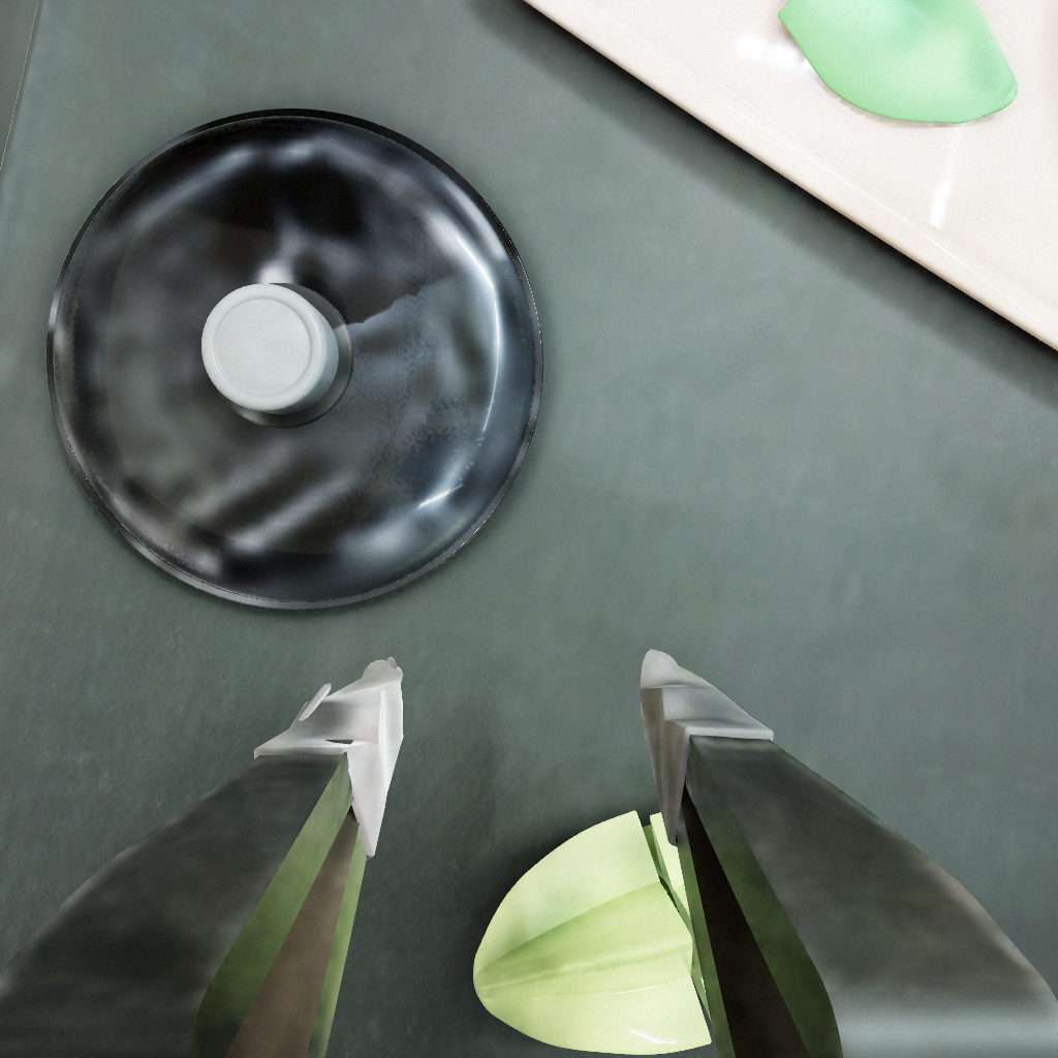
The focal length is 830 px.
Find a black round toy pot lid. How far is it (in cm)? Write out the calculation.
Position in the image: (306, 281)
Opposite edges: (294, 108), (294, 610)
Apparent size = 610 − 108 = 502 px
Real size ≈ 11.3 cm
Distance = focal length × real size / apparent size = 830 × 11.3 / 502 = 18.7 cm
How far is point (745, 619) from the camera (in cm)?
20.5
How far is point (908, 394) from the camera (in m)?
0.202
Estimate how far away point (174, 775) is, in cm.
20.7
